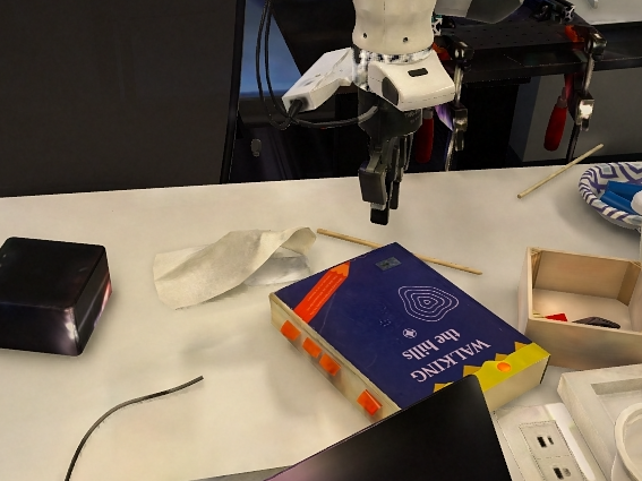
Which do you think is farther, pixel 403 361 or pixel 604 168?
pixel 604 168

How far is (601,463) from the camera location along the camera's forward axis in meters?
0.80

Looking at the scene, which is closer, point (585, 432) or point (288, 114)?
point (585, 432)

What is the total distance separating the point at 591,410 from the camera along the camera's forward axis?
0.83m

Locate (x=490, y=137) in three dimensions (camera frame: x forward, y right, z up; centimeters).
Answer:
(135.2, 27.0, 16.3)

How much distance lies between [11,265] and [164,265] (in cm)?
18.5

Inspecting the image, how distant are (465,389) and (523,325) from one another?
301 mm

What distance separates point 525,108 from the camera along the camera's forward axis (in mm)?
2487

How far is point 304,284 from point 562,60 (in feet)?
1.78

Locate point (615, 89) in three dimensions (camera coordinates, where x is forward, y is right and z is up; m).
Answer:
(2.454, 0.844, 0.431)

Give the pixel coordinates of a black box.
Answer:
(22,310)

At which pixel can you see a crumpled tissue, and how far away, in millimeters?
[172, 277], 1005 millimeters

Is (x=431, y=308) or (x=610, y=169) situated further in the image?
(x=610, y=169)

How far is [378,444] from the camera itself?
59.7 cm

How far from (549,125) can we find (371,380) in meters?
0.67

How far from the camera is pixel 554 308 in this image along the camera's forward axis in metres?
0.99

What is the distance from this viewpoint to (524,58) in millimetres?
1213

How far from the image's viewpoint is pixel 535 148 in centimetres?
252.0

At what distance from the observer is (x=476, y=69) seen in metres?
1.18
